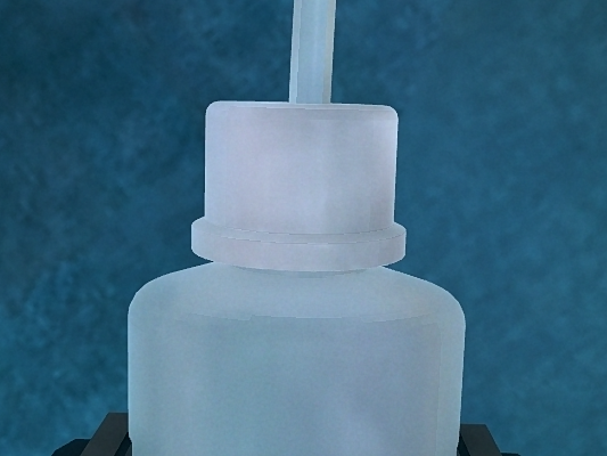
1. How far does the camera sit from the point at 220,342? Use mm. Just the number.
122
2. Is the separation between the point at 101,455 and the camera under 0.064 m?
nope
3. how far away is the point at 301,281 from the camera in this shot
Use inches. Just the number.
5.1
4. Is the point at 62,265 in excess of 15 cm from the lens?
yep
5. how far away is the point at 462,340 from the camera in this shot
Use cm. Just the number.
13.6
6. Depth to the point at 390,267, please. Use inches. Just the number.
13.4
